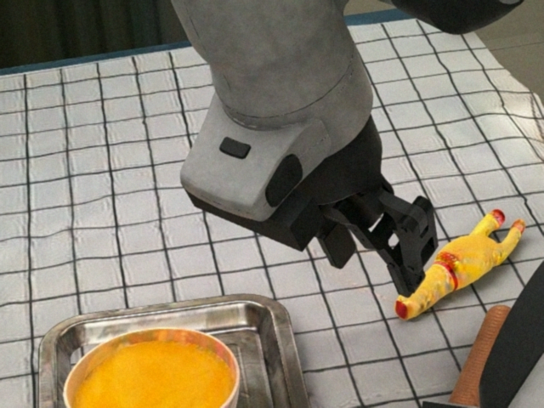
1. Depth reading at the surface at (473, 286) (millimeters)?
Roughly 1109 mm.
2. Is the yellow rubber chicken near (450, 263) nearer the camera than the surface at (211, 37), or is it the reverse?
The surface at (211, 37) is the nearer one.
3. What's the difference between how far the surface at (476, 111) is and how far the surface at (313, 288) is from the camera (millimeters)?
The surface at (476, 111) sits 224 mm further back.
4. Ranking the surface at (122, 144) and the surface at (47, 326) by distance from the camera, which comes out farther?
The surface at (122, 144) is further away.
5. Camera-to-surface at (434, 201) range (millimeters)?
Its depth is about 1217 mm.
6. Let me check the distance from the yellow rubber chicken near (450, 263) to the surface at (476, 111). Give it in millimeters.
The distance is about 292 mm.
